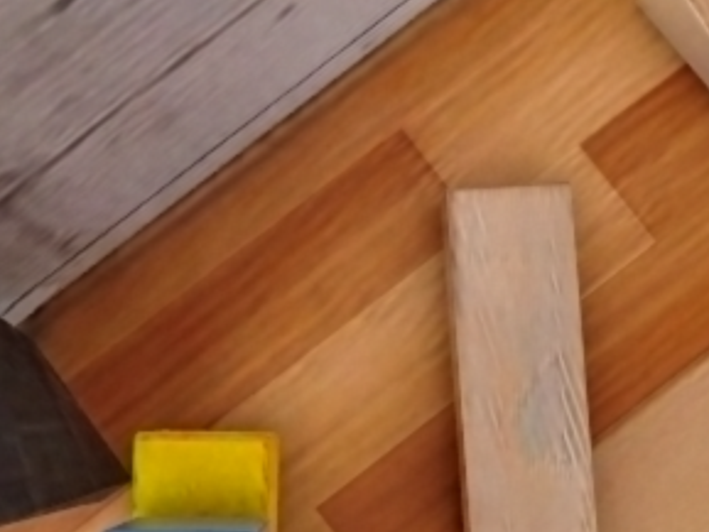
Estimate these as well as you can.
From the look of it, the plain wood block near (x=499, y=302) is 22.7 centimetres from the camera.
From the look of it, point (x=506, y=114) is 25.0 centimetres from the camera.
From the look of it, point (x=617, y=74) is 25.1 centimetres from the camera.
From the look of it, point (x=494, y=378) is 22.4 centimetres from the camera.
From the look of it, point (x=452, y=467) is 23.6 centimetres from the camera.
From the look of it, point (x=673, y=99) is 25.1 centimetres from the camera.
